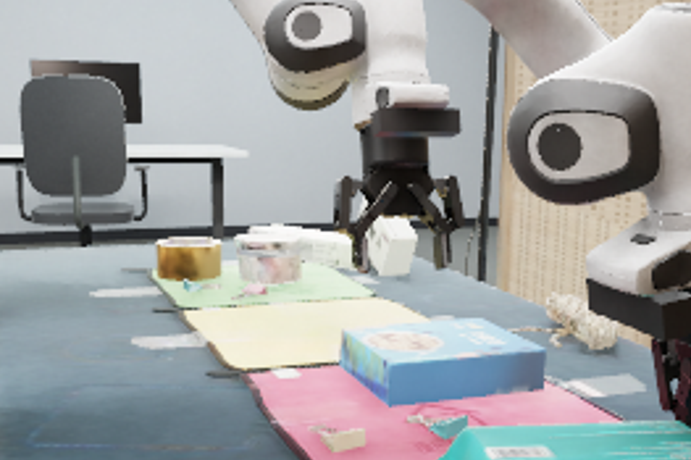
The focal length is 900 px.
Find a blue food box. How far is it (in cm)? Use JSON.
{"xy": [379, 358], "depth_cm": 84.2}
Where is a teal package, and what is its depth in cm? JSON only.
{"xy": [497, 458], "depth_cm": 59.8}
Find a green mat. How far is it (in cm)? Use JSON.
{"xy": [316, 277], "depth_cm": 142.9}
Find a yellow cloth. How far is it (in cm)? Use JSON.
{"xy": [311, 327], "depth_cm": 111.3}
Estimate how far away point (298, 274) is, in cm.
139.1
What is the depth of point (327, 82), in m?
1.008
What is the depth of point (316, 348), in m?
1.019
